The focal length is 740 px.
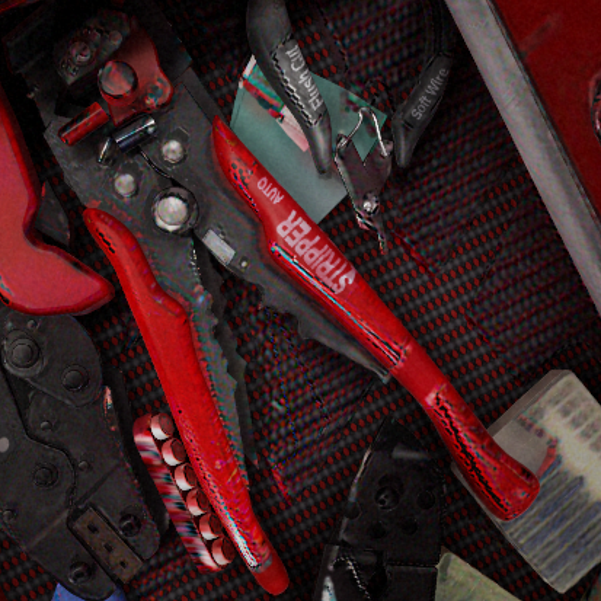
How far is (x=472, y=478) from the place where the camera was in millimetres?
219

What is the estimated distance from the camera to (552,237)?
251 millimetres

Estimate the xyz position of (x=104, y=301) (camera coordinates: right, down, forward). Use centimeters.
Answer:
(-5.9, 0.0, 22.0)

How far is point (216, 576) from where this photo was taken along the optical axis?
0.23 m

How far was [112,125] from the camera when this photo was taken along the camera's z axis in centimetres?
22.0

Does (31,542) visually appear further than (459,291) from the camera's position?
No

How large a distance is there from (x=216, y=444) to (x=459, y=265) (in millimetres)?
99

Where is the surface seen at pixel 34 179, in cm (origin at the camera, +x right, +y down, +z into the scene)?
(-7.8, -3.5, 21.6)

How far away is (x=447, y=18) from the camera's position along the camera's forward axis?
224mm

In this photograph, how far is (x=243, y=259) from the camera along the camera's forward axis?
0.22 meters

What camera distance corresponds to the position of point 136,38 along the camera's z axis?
0.709ft

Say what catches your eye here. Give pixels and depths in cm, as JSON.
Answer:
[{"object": "grey handled flush cutter pliers", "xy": [354, 170], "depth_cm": 23.6}, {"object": "red handled wire stripper", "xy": [143, 147], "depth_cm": 21.8}, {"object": "red bit holder strip", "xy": [157, 450], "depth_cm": 21.5}]

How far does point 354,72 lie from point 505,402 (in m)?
0.12

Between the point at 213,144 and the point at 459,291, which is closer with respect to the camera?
the point at 213,144

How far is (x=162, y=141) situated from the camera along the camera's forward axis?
21.9cm

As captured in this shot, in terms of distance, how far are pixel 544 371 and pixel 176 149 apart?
0.453 ft

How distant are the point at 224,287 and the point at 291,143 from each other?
0.05 metres
